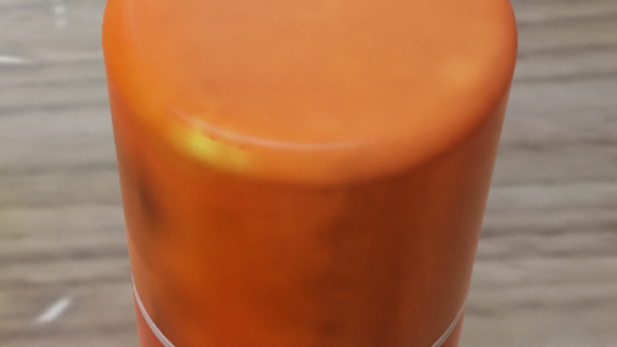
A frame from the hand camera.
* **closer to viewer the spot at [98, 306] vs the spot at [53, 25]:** The spot at [98, 306].
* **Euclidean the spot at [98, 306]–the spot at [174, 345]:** 104 mm.
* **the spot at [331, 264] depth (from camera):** 84 mm.
